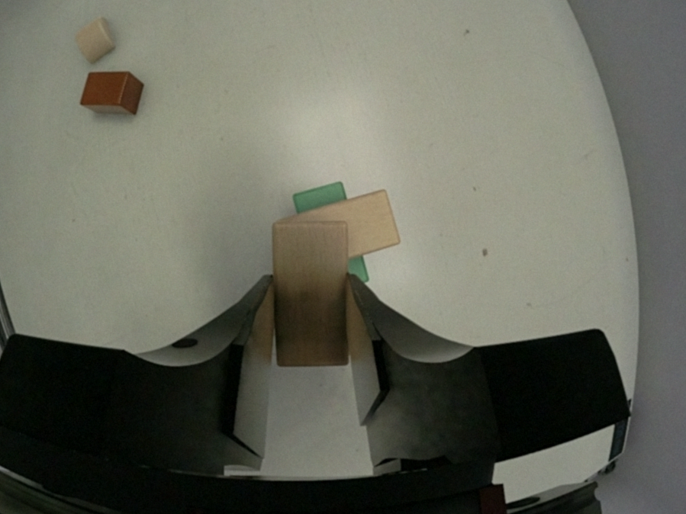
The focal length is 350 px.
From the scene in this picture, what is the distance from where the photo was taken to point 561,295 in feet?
1.003

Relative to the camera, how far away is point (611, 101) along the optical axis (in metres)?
0.297

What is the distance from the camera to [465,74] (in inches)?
10.71

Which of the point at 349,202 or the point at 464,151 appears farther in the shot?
the point at 464,151

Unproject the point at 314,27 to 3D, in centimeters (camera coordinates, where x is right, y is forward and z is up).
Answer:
(-2.4, 25.4, 19.9)

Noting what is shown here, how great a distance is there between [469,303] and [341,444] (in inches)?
7.01

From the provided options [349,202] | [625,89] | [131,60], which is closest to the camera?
[349,202]

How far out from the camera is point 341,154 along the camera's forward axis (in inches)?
10.58

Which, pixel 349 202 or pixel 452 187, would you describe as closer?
pixel 349 202

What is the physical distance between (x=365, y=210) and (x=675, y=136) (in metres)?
0.352

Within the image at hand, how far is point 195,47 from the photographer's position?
24.5 cm

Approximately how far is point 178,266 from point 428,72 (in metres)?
0.273

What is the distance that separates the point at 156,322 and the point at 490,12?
1.433 feet

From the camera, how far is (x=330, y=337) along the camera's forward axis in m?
0.141

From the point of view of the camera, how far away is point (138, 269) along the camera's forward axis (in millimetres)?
260

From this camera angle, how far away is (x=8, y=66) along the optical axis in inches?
8.46

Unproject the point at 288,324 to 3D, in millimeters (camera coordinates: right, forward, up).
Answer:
(-22, 139, -28)
